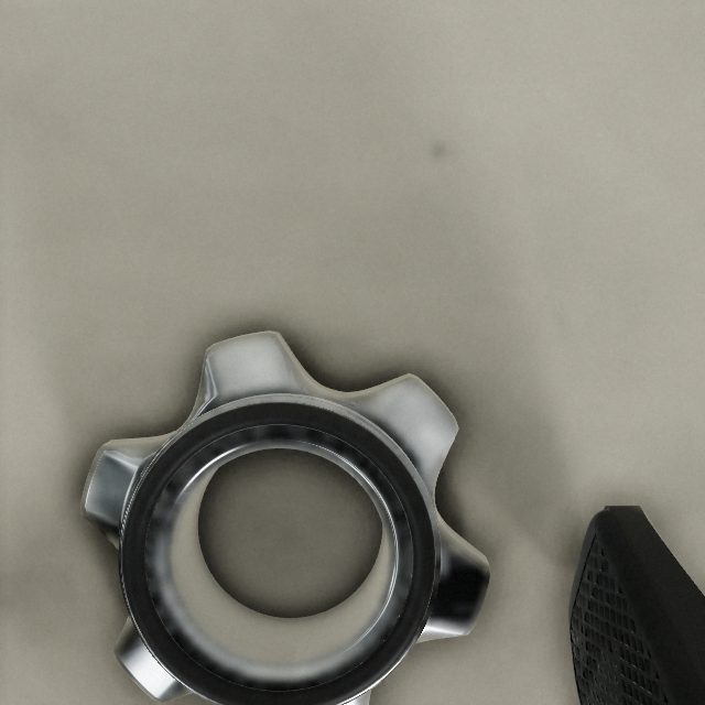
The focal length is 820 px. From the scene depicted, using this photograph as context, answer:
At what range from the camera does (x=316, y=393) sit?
10.1cm

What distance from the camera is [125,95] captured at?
113 millimetres

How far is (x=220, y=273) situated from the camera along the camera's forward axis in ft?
0.370

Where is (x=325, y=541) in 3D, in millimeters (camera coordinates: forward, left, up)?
(113, 4, -26)

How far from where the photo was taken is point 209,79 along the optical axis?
113mm

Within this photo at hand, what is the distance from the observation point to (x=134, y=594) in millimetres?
95

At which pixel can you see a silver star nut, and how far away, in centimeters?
(354, 654), 9.6 centimeters

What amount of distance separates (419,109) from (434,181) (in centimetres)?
1.0

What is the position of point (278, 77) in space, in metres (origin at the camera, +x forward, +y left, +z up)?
(0.113, 0.010, 0.038)

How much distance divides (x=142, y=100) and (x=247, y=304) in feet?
0.103

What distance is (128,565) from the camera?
95mm

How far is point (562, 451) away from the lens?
11.3 cm

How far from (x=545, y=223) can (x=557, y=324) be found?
0.014m

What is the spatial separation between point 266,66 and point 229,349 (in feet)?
0.131

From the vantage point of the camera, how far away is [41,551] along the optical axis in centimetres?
11.3
